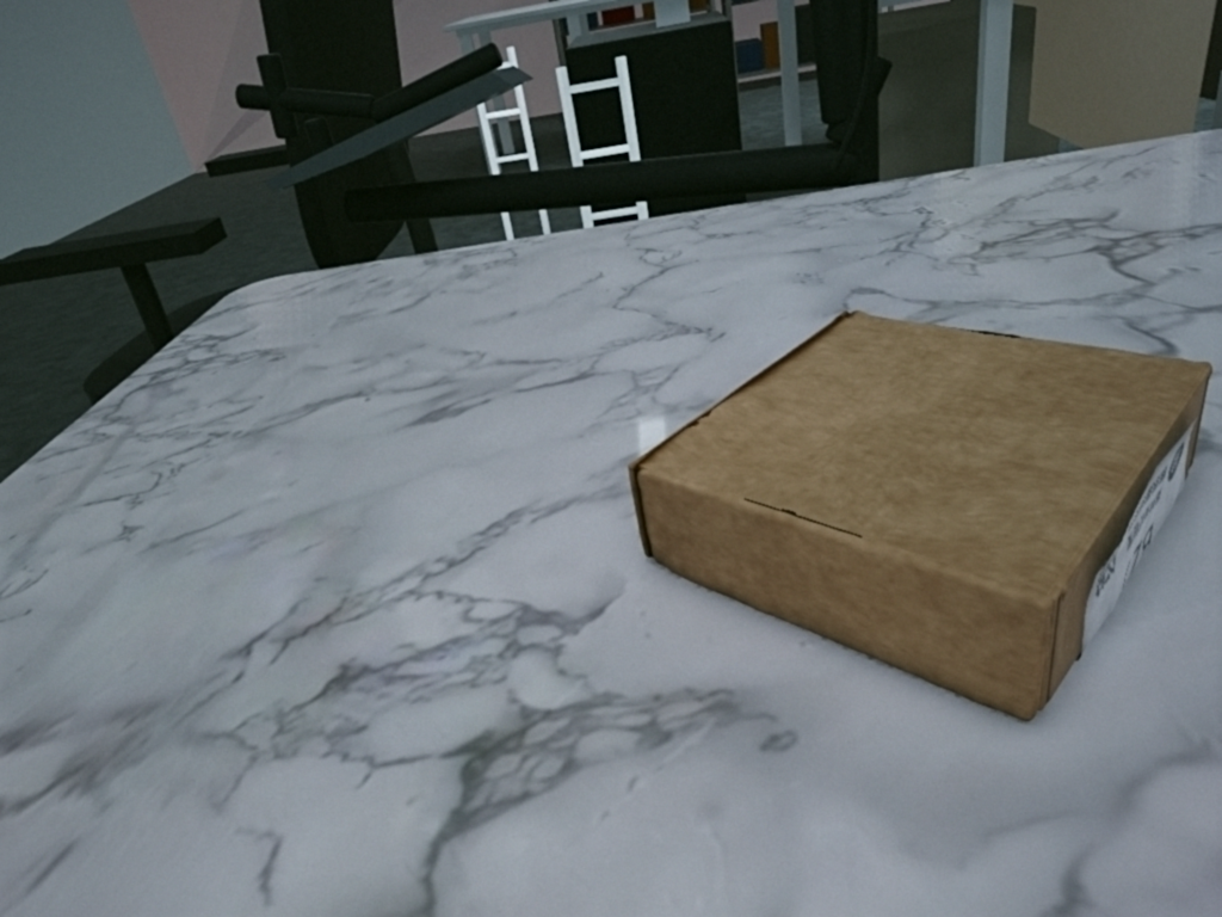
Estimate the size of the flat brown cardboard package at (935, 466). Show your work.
True span: about 10.7 cm
Edge pixels: (741, 384), (1143, 554)
Span in pixels = sqrt((1143 - 741)^2 + (554 - 384)^2) = 436 px
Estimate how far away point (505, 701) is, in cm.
20.3
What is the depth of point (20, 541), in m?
0.31
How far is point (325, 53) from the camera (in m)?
1.08
